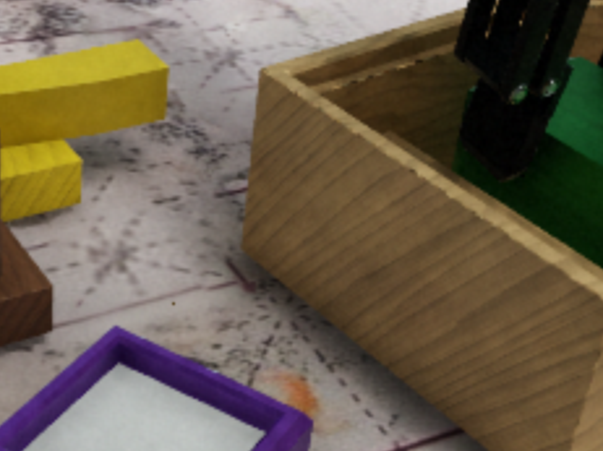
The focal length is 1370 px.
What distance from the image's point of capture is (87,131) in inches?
13.92

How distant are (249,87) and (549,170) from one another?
4.91 inches

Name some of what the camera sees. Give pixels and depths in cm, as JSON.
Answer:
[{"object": "yellow block", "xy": [108, 82], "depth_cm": 34.8}]

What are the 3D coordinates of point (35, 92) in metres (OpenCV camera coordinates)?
(-0.067, -0.033, 0.340)

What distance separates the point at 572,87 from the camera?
0.340 metres

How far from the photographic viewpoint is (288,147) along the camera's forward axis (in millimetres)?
314

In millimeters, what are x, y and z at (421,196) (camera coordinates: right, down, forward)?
(25, -6, 284)

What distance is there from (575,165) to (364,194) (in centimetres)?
5.2

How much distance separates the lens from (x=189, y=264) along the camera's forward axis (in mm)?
339

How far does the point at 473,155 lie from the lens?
32.9cm

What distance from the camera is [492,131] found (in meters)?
0.321

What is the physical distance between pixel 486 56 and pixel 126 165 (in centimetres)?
11.7

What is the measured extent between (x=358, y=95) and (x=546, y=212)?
5.2 centimetres

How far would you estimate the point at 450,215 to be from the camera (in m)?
0.279

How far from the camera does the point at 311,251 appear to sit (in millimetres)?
319
